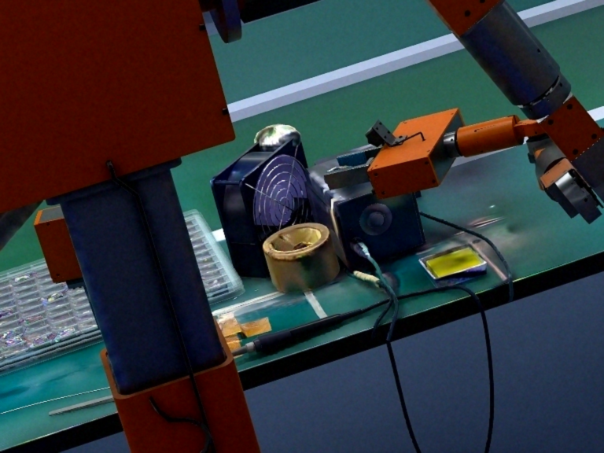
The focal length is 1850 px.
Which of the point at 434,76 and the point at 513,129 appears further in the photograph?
the point at 434,76

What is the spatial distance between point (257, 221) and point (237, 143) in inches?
21.12

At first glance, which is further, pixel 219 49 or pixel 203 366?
pixel 219 49

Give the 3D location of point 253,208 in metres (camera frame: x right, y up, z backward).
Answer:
(-0.067, 0.026, -2.584)

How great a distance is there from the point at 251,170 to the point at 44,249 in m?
0.315

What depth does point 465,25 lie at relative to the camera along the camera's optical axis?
1.955 metres

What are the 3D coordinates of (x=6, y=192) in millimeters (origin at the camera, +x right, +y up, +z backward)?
(-304, 35, -1909)

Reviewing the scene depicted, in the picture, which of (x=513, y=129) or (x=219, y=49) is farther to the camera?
(x=219, y=49)

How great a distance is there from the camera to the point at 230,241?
257.3cm

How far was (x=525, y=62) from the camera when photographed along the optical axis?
1.981 m

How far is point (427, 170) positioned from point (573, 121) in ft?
1.265

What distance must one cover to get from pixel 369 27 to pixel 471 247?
104.7 cm

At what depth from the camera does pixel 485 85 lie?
3085 millimetres

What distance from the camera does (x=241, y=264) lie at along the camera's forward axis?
2584 millimetres

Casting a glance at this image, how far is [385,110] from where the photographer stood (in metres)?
3.089

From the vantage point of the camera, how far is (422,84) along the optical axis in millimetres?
3157

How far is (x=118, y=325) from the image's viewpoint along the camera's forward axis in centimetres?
201.9
